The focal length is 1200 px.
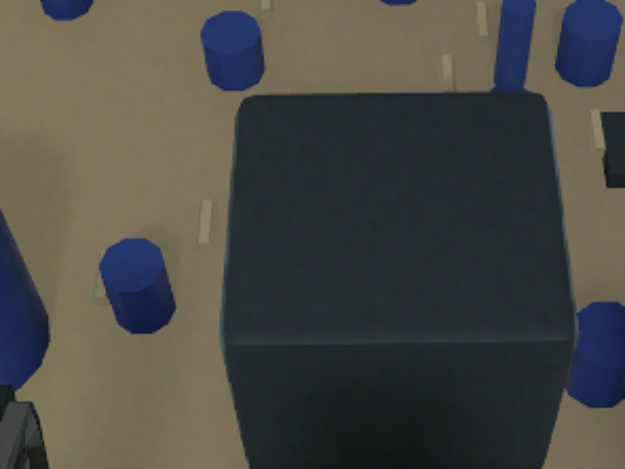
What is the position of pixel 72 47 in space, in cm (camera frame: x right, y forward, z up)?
(-4.6, 23.3, 3.6)

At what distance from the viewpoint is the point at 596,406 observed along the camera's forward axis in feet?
0.607

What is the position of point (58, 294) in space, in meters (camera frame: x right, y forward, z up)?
(-0.042, 0.202, -0.010)

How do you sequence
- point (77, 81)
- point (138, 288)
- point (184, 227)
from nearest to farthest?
point (138, 288) → point (184, 227) → point (77, 81)

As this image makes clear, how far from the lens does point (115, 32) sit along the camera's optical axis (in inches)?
9.26

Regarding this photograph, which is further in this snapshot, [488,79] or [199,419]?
[488,79]

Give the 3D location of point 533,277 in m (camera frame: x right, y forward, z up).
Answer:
(0.028, 0.150, -0.005)

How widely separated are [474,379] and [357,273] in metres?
0.020

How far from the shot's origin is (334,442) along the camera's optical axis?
0.168 m

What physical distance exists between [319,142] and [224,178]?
0.053 metres

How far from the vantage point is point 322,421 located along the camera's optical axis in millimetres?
163

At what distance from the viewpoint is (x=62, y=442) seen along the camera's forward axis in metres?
0.187

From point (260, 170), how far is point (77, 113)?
0.074 metres

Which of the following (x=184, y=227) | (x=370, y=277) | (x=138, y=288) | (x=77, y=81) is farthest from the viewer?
(x=77, y=81)

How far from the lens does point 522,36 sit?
0.210 meters

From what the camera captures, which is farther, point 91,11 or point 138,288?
point 91,11

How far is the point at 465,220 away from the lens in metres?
0.155

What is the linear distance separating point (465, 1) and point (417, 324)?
0.108 m

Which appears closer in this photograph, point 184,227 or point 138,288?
point 138,288

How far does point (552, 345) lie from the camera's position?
146 millimetres

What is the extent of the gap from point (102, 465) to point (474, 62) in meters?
0.101

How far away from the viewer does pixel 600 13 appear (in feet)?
0.705
